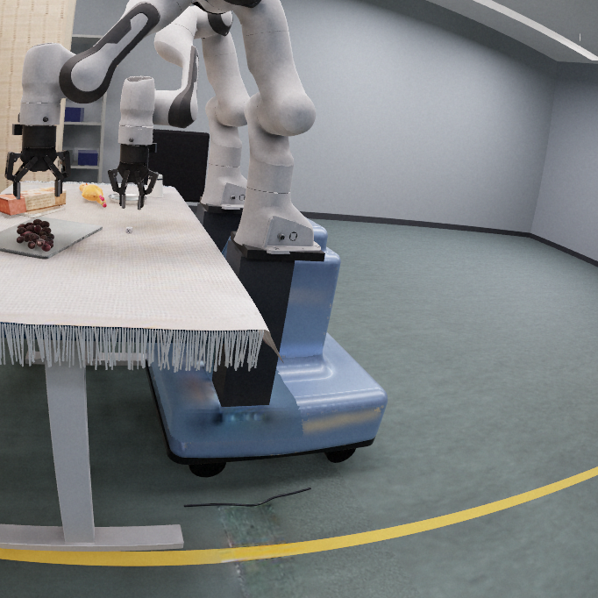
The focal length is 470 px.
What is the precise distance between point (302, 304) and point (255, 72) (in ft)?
2.335

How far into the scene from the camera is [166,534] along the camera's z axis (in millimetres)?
1140

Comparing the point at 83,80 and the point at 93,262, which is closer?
the point at 83,80

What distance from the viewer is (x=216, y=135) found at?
1.509 meters

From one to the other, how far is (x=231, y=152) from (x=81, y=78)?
79.8cm

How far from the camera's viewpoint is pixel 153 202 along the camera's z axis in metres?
1.551

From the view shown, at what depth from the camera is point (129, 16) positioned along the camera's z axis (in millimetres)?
756

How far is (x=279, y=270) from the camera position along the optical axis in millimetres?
1166

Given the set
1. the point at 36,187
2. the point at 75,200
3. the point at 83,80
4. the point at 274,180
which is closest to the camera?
the point at 83,80

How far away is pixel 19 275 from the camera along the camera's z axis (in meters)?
0.774

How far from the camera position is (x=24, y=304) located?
0.671 meters

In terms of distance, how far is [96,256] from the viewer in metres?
0.946

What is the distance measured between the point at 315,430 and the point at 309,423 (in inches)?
1.71

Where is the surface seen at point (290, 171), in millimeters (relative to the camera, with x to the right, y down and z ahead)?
(-15, -306, 1107)

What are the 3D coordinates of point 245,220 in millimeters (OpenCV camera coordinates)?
(-128, -192, 1135)

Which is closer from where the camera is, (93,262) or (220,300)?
(220,300)

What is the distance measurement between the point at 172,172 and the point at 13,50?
1.268 metres
